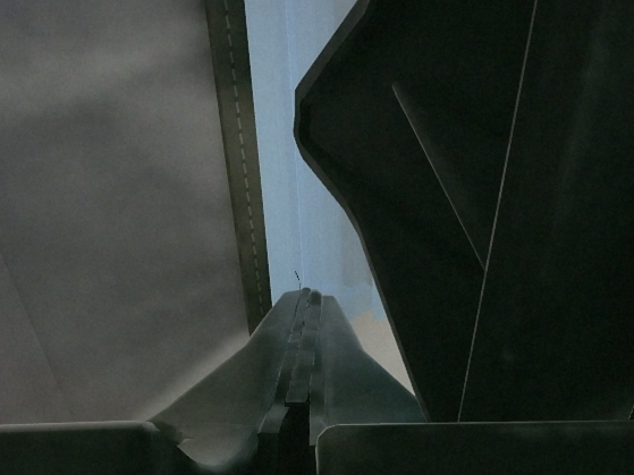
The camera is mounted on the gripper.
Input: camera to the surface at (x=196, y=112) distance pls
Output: 130 millimeters.
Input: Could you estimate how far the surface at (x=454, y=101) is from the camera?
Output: 87 millimeters.
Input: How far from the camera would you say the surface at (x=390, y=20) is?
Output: 95 millimeters.
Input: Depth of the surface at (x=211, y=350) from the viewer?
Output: 153 millimeters.
